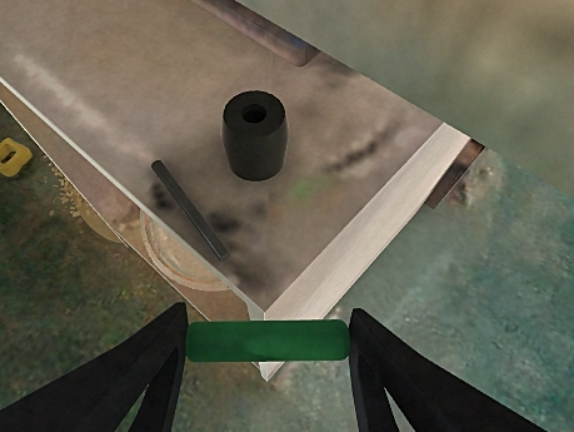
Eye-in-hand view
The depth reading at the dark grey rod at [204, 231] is 252 millimeters.
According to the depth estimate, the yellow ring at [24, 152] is 1055 millimeters from the camera.
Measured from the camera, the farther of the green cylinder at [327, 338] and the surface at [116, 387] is the green cylinder at [327, 338].
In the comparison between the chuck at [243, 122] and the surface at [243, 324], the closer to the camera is the surface at [243, 324].
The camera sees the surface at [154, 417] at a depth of 85 millimeters.
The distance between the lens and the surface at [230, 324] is 111 millimeters.
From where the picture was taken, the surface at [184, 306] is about 106 millimeters away.
